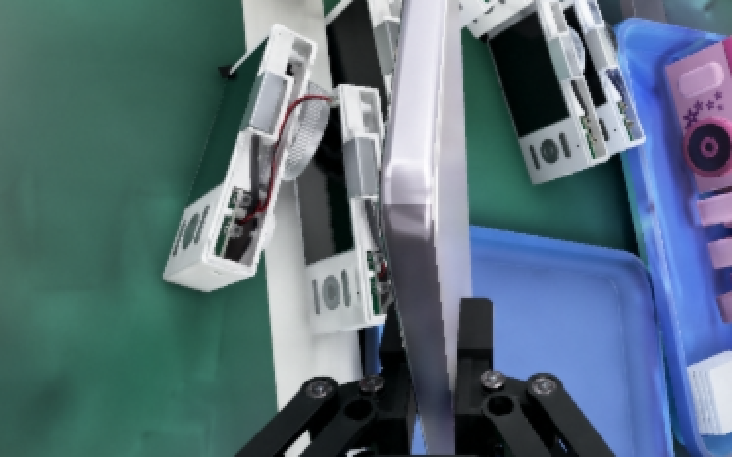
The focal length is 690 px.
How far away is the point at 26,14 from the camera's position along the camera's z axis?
0.338 meters

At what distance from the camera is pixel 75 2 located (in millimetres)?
350

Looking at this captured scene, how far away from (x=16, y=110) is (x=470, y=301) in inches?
9.81

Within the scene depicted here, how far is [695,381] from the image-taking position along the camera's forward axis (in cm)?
48.6

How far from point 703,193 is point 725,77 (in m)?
0.103

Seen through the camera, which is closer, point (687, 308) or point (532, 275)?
point (532, 275)

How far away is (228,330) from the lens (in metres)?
0.352

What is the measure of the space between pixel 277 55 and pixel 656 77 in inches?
14.87

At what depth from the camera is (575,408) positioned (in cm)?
12.7

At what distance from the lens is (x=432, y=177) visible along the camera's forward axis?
3.79 inches

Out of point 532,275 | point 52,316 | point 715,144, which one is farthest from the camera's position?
point 715,144

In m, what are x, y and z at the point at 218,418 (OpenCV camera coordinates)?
(-0.065, 0.088, 0.341)

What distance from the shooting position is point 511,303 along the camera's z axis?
17.62 inches

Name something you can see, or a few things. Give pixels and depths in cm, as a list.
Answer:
- white phone (432, 150): 9.9 cm

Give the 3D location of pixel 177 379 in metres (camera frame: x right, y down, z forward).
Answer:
(-0.082, 0.068, 0.336)

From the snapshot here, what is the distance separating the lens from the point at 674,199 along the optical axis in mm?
544

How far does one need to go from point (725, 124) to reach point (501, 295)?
0.808 feet
